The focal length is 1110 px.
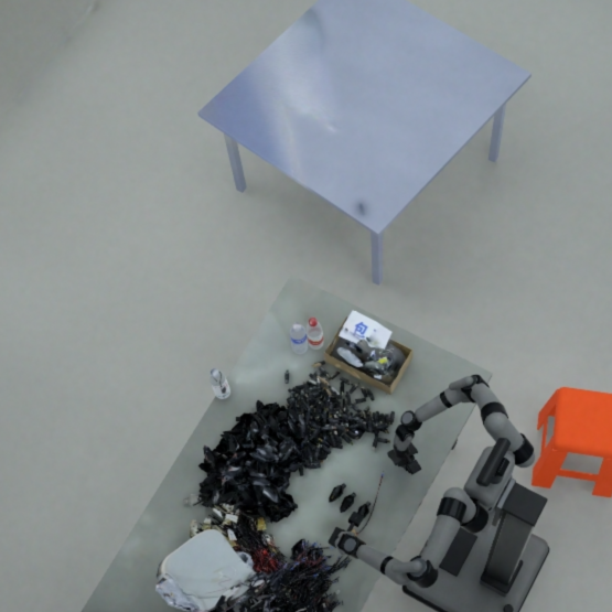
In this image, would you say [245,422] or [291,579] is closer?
[291,579]

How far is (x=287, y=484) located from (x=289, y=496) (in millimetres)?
47

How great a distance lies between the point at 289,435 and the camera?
169.75 inches

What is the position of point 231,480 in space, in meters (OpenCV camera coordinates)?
(-0.284, 0.660, 4.195)

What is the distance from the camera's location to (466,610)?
15.225 feet

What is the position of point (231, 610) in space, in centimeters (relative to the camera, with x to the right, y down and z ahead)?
(-27.6, 112.1, 406.9)

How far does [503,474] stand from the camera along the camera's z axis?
3591 millimetres

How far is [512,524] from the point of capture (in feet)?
12.701

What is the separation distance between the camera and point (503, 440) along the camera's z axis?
3.617 m

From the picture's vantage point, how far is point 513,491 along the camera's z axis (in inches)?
149.78

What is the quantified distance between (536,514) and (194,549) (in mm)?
1253

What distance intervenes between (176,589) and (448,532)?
3.551 ft

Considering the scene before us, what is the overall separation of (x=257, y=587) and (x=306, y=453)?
56.9 cm

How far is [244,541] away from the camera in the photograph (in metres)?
4.169

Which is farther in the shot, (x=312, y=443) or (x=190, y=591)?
(x=312, y=443)

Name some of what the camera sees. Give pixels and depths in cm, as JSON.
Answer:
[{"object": "white plastic sheet", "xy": [197, 576], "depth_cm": 407.3}]

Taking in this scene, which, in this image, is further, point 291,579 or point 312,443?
point 312,443

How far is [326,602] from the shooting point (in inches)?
160.17
